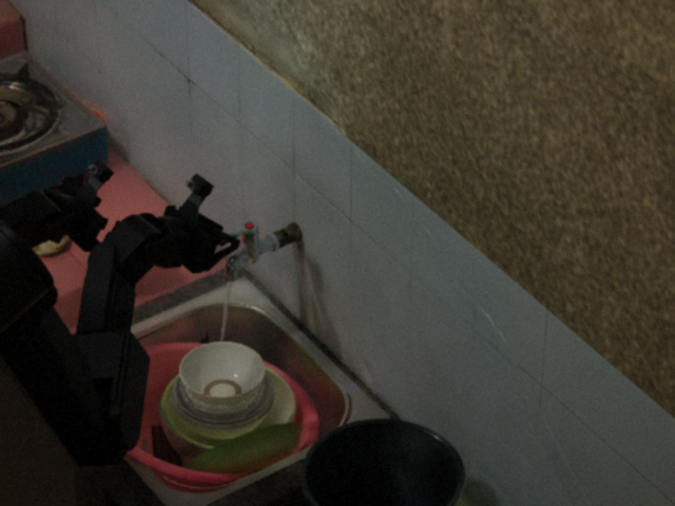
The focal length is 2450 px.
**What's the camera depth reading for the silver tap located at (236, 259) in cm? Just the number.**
375

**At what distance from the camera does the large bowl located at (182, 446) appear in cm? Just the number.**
379

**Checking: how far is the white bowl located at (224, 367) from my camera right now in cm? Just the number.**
386

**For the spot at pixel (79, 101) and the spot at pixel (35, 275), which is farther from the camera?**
spot at pixel (79, 101)

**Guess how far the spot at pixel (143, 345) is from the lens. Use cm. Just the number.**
389

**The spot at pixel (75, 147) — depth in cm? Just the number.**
416

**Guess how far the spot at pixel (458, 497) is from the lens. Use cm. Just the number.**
343

